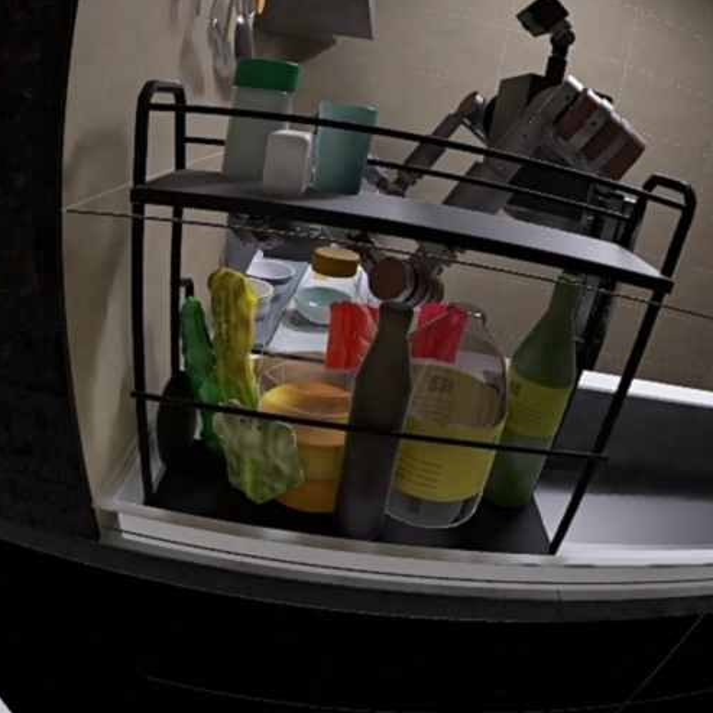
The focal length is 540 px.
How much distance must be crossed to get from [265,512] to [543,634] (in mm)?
434

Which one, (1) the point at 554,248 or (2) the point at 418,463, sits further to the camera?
(2) the point at 418,463

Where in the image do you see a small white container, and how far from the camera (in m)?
[292,167], 0.376 m

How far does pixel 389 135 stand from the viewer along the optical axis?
351mm

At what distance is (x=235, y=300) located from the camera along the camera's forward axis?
50.1 centimetres

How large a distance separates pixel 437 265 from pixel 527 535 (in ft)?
1.335

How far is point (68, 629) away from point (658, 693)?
0.852 meters

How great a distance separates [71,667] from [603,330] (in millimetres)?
1320

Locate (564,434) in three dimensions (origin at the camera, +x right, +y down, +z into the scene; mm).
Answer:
(418, 158, 1013)

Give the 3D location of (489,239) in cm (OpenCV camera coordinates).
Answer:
(9.5, -8.5, 37.0)

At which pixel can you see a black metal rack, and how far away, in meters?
(200, 194), 0.363 meters

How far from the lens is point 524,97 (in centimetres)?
94.1

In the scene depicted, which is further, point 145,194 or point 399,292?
point 399,292

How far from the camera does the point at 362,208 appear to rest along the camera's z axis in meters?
0.388

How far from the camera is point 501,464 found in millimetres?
563

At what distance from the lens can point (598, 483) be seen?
102.3 centimetres

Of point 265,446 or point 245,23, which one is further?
point 245,23

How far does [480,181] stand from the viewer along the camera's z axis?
1.487 feet

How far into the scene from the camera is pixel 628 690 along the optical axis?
600 mm

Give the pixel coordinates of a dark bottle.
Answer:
[373, 388]
